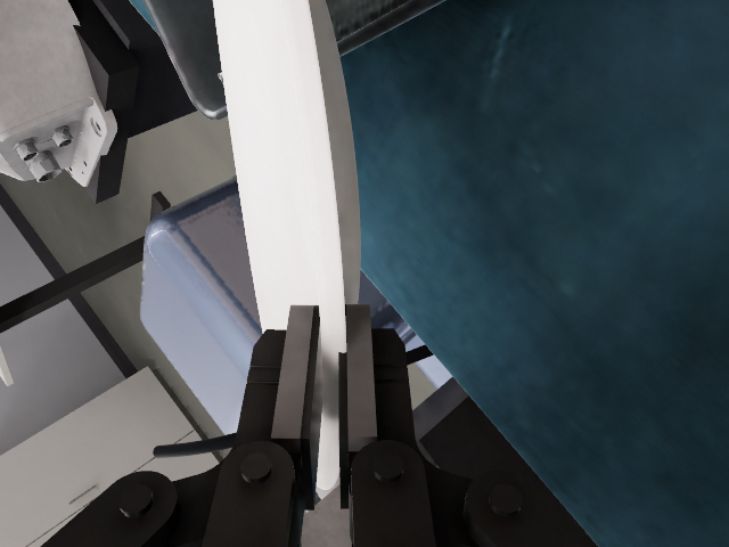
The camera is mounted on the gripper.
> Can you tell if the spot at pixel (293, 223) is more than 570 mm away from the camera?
no
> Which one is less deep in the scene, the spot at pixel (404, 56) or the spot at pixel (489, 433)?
the spot at pixel (404, 56)
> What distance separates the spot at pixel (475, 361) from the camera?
372 mm
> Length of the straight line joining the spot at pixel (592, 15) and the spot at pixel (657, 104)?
38 mm
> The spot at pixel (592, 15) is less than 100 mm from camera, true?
no
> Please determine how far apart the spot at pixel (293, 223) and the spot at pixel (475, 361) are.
149 mm
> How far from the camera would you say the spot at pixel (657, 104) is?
229 mm
